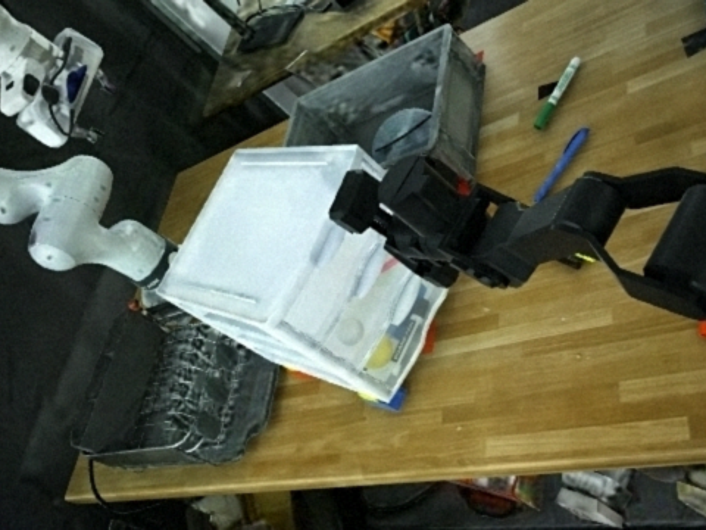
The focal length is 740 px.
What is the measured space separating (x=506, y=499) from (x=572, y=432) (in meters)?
0.756

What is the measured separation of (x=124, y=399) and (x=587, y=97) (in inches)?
40.01

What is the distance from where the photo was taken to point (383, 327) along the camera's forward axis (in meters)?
1.022

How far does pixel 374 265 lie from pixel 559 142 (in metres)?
0.405

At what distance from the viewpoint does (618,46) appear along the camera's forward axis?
3.928 ft

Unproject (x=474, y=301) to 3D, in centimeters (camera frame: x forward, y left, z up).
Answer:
(112.8, -18.4, -5.5)

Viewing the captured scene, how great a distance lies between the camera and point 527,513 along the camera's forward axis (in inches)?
61.50

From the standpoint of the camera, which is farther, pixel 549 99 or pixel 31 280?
pixel 31 280

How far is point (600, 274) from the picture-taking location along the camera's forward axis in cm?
100.4

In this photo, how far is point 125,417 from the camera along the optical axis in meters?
1.450

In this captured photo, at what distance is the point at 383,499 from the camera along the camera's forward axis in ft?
5.982

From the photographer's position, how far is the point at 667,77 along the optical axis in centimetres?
110.0

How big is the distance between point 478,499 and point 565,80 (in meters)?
0.919

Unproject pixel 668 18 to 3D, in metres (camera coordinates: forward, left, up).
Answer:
(1.156, -0.490, 0.383)

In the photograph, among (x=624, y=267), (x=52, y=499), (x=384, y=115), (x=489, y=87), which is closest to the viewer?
(x=624, y=267)

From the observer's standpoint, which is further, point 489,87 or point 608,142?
point 489,87

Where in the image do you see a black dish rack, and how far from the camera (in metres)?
[224, 354], 1.278 metres

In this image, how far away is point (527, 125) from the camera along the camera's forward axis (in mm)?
1244
